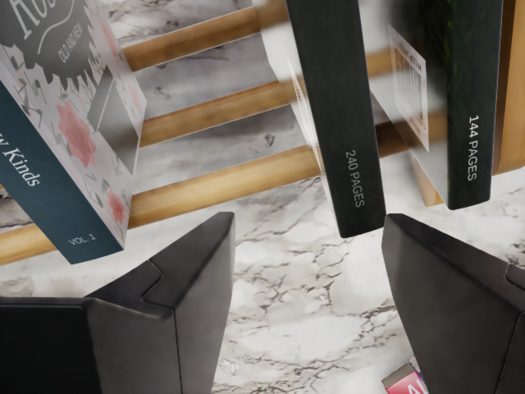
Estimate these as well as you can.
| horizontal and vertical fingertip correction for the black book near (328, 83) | 5 mm to the right, then 35 mm up. |
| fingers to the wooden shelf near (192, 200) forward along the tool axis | 77 mm. |
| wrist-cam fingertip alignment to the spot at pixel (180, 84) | 69 mm to the left, then 2 mm up. |
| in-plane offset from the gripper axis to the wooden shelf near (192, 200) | 43 mm to the left, then 26 mm down. |
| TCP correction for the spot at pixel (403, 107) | 40 mm to the right, then 17 mm up. |
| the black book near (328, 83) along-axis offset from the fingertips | 13 mm. |
